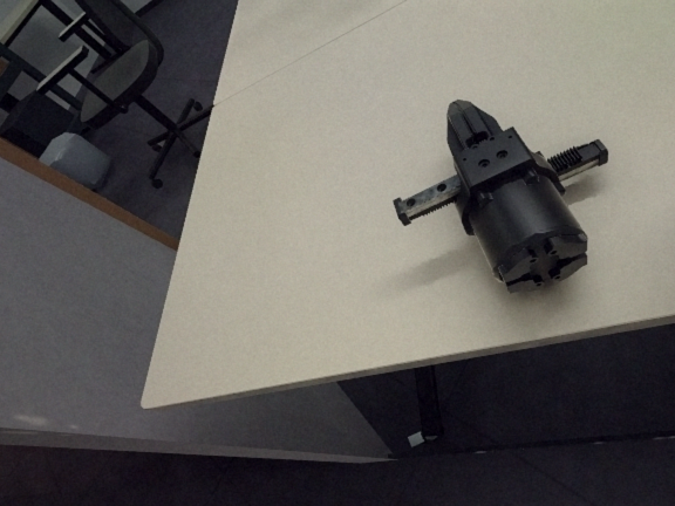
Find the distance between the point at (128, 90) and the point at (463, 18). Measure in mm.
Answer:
I get 1882 mm.
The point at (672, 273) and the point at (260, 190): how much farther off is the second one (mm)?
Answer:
It's 219 mm deeper.
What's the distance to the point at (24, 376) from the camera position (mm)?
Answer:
Somewhere near 391 mm.
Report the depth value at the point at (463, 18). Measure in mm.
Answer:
Roughly 365 mm from the viewpoint.
